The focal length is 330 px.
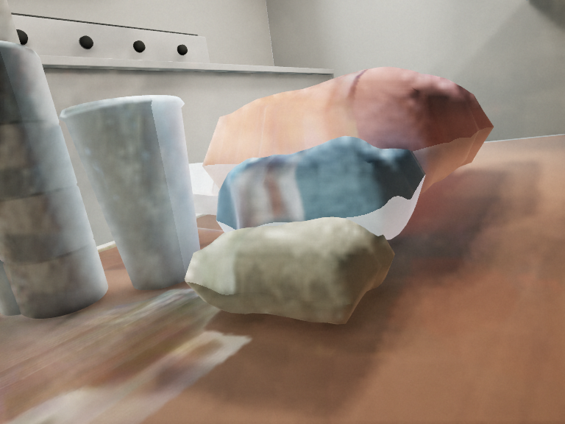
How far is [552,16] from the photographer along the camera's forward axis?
149.3 centimetres

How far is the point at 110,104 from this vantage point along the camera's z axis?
17.8 cm

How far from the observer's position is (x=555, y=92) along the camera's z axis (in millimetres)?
1555

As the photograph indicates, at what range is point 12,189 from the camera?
0.181 meters

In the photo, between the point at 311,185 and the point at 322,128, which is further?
the point at 322,128

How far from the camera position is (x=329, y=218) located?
0.494 ft

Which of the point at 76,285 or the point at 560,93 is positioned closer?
the point at 76,285

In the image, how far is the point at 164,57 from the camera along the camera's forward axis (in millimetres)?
1440

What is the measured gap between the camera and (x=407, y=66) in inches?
77.15

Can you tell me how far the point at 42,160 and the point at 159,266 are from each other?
0.088 metres

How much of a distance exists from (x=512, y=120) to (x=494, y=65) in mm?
289

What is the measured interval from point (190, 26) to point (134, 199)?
2.242m

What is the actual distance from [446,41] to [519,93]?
45.9 centimetres

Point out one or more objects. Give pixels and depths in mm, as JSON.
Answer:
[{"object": "wrapped pack", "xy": [304, 264], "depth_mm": 132}, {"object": "whitish cylinder", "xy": [145, 181], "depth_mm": 196}]

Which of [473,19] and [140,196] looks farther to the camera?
[473,19]

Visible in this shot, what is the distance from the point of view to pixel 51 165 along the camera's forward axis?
0.190 metres

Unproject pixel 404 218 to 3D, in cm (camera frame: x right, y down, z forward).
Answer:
(7.8, 0.4, 21.2)

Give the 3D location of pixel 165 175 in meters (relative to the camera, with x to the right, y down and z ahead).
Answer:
(-0.071, -0.022, 0.202)
